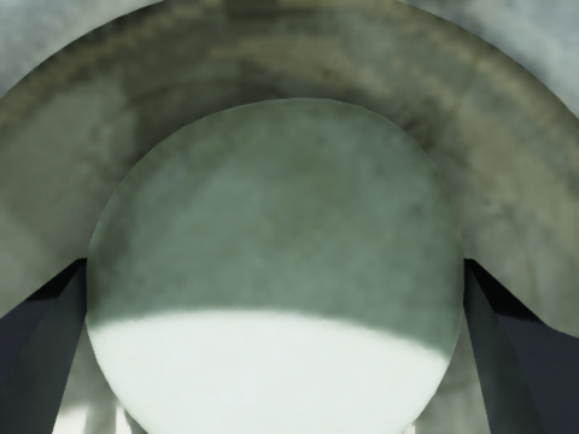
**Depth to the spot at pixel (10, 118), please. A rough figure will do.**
0.16 meters from the camera.

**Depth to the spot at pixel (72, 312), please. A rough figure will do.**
0.13 meters from the camera.

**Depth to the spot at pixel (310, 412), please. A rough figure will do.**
0.13 meters from the camera.

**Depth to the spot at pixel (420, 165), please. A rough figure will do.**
0.13 meters from the camera.

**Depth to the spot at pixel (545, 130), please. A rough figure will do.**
0.16 meters from the camera.

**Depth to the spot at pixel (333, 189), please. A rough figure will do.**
0.13 meters from the camera.

